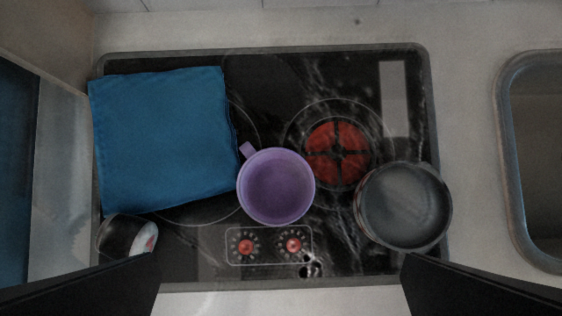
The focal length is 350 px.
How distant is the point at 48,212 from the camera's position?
281 mm

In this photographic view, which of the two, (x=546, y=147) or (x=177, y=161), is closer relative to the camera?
(x=177, y=161)

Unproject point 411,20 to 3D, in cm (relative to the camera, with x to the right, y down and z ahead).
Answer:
(11.1, -11.7, 30.0)

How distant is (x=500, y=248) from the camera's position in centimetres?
27.5

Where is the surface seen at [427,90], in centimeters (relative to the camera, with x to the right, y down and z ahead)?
(11.9, -5.5, 28.7)

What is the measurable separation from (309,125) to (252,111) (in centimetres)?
4.7

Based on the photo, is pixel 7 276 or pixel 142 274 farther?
pixel 7 276

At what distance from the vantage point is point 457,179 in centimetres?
28.2

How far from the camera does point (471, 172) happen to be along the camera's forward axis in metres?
0.283

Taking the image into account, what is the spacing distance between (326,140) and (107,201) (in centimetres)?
17.7

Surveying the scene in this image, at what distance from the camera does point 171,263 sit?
0.890 feet

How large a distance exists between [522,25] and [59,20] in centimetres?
36.6

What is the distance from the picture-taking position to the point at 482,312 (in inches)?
2.64

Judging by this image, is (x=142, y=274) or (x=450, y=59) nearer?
(x=142, y=274)

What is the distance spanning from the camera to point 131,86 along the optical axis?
28.3 cm

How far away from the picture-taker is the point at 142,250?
0.245 metres

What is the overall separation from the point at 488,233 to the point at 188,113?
253 mm
